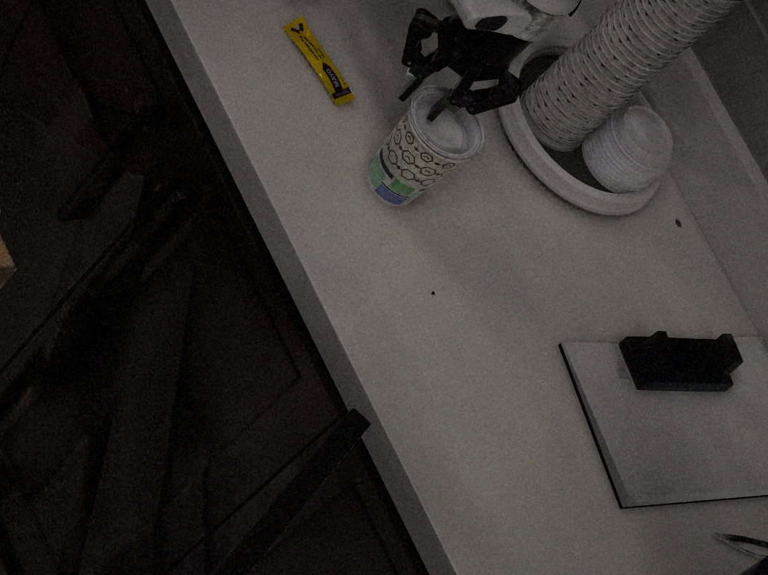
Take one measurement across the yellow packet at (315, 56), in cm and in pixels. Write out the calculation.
Physical size ≈ 11.0 cm
Opposite edges: (292, 21), (346, 102)
Size in pixels = √((346 − 292)² + (102 − 21)²) = 97 px
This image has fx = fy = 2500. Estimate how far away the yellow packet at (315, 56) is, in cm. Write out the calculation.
Distance = focal length × physical size / size in pixels = 2500 × 11.0 / 97 = 283.5 cm
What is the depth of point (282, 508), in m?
2.09
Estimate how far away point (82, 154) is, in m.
2.89
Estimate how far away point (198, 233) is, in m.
2.75
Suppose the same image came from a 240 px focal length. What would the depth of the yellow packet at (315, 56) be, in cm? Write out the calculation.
Distance = focal length × physical size / size in pixels = 240 × 11.0 / 97 = 27.2 cm
